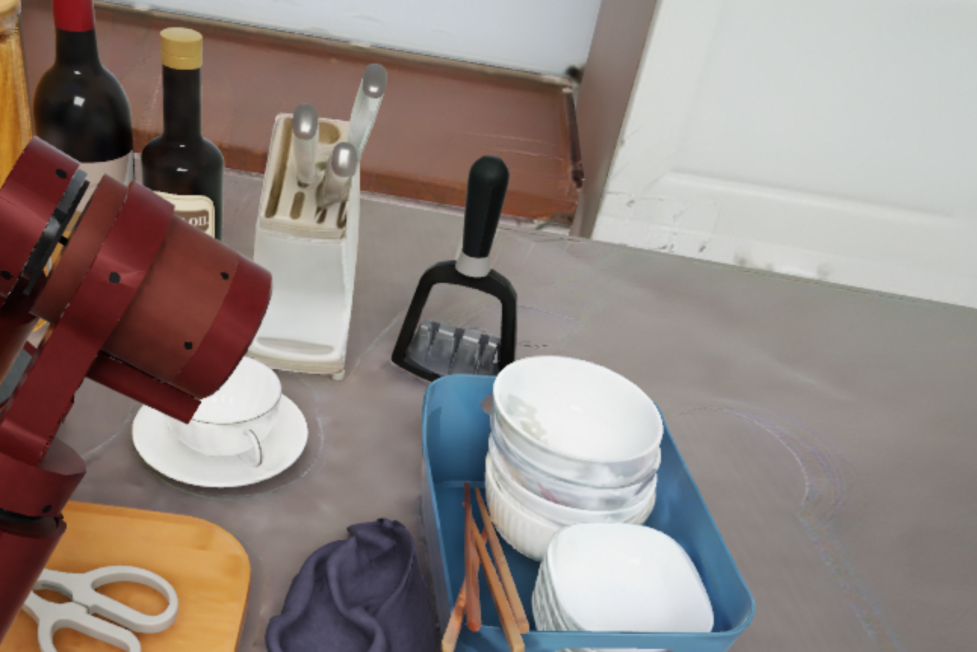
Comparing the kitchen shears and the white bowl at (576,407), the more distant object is the white bowl.
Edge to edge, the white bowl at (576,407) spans 113 mm.
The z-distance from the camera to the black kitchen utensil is 836 mm.
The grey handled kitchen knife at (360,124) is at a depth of 649 mm.
